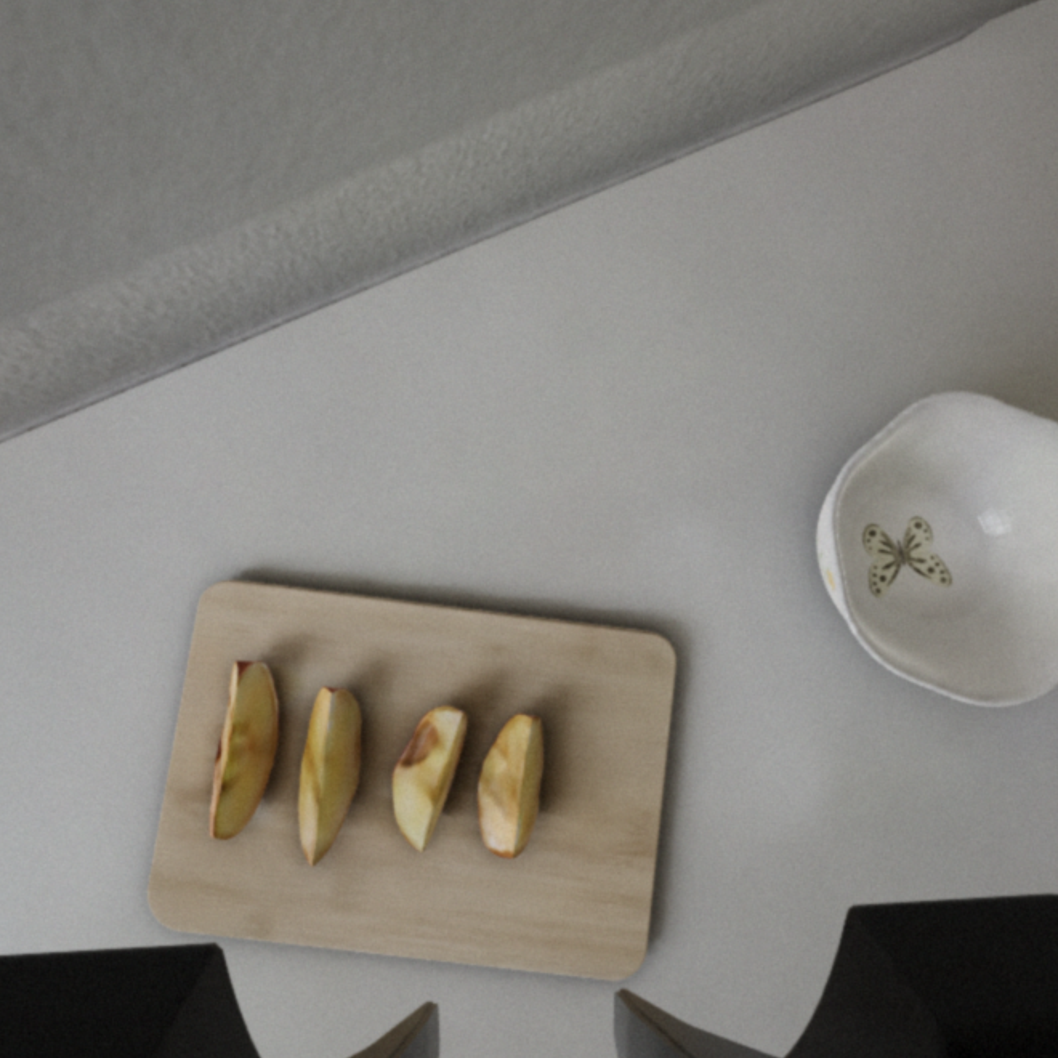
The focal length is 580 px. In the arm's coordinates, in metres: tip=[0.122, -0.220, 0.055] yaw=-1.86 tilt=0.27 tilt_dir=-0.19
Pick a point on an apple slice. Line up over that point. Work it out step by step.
Apple slice: pixel (500, 794)
Going straight down, the gripper lands at: (525, 796)
Offset right in the image ≈ -0.010 m
Offset up in the image ≈ -0.001 m
Image right, in the arm's axes = (cos(yaw), sin(yaw)) = (cos(-1.86), sin(-1.86)) = (-0.285, -0.958)
Image up, in the arm's axes = (-sin(yaw), cos(yaw)) = (0.958, -0.285)
Move = offset right · image right + offset up · image up = -0.010 · (-0.285, -0.958) + (-0.001) · (0.958, -0.285) = (0.002, 0.010) m
New position = tip + move = (0.122, -0.220) + (0.002, 0.010) = (0.124, -0.210) m
Length of the move = √(0.002² + 0.010²) = 0.010 m
Lined up before the move (within 0.02 m)? 0.010 < 0.02, so yes
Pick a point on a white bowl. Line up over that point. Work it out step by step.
White bowl: pixel (943, 529)
Going straight down, the gripper lands at: (525, 796)
Offset right in the image ≈ 0.204 m
Offset up in the image ≈ 0.110 m
Image right, in the arm's axes = (cos(yaw), sin(yaw)) = (cos(-1.86), sin(-1.86)) = (-0.285, -0.958)
Image up, in the arm's axes = (-sin(yaw), cos(yaw)) = (0.958, -0.285)
Move = offset right · image right + offset up · image up = 0.204 · (-0.285, -0.958) + 0.110 · (0.958, -0.285) = (0.047, -0.227) m
New position = tip + move = (0.122, -0.220) + (0.047, -0.227) = (0.169, -0.447) m
Length of the move = √(0.047² + (-0.227)²) = 0.232 m
Lined up before the move (within 0.02 m)? 0.232 ≥ 0.02, so no
